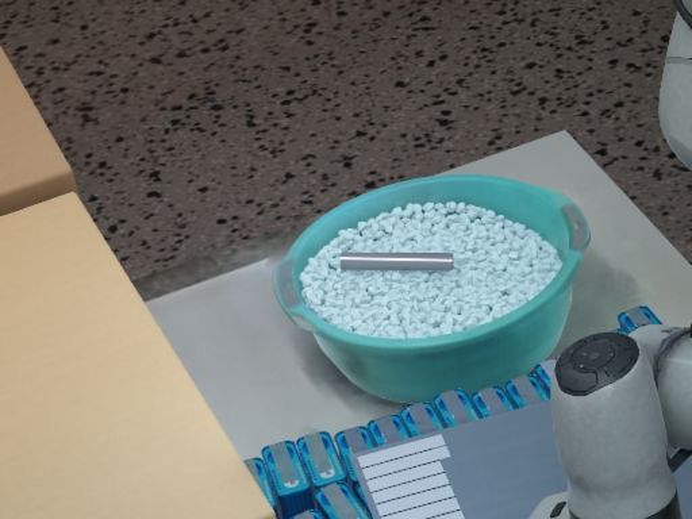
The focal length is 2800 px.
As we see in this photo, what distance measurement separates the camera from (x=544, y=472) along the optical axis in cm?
261.8

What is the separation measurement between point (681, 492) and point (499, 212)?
0.552m

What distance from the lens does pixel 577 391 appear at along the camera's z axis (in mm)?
2170

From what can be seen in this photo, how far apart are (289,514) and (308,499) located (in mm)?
23

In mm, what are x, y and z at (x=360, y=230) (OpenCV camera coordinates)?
(15, -31, 3015)

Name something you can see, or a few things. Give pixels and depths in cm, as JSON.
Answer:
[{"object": "metal cylinder", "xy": [388, 258], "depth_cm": 293.6}]

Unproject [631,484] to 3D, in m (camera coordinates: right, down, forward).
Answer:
(0.224, 0.177, 2.193)

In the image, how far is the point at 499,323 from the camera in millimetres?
2794

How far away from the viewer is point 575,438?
2182mm

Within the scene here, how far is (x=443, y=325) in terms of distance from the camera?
9.362 feet

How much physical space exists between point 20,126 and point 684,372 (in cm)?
56.6

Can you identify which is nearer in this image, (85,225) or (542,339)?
(85,225)

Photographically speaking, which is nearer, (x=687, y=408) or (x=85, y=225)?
(x=85, y=225)

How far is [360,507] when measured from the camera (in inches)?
103.46

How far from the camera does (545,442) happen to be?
2.654 meters

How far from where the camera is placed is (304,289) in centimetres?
291.1

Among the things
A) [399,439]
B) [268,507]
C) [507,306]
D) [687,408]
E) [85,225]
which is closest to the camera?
[268,507]

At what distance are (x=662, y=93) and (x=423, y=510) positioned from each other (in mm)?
533
